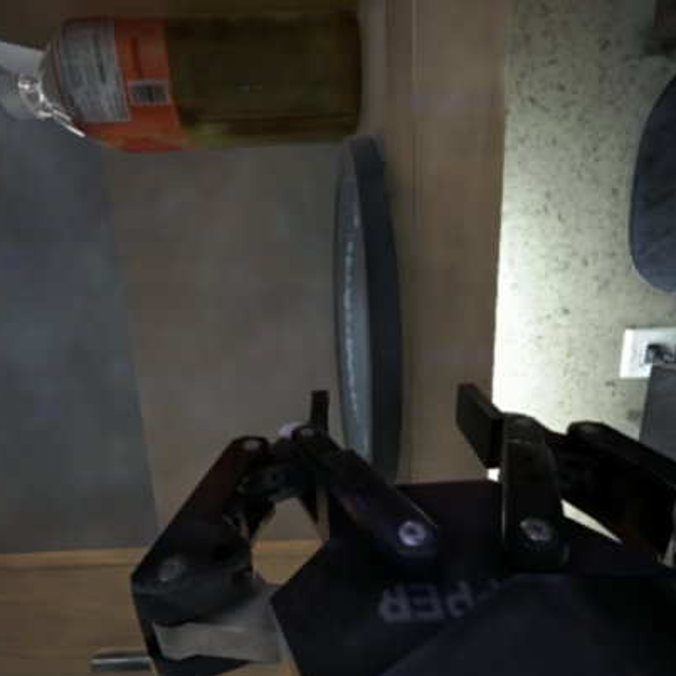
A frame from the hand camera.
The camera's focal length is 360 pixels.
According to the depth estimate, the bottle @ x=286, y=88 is 28.9 centimeters from the camera.
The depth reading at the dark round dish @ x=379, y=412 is 18.0 centimeters.
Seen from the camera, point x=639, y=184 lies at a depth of 45.9 centimeters.
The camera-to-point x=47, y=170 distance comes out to 39.1 centimeters.
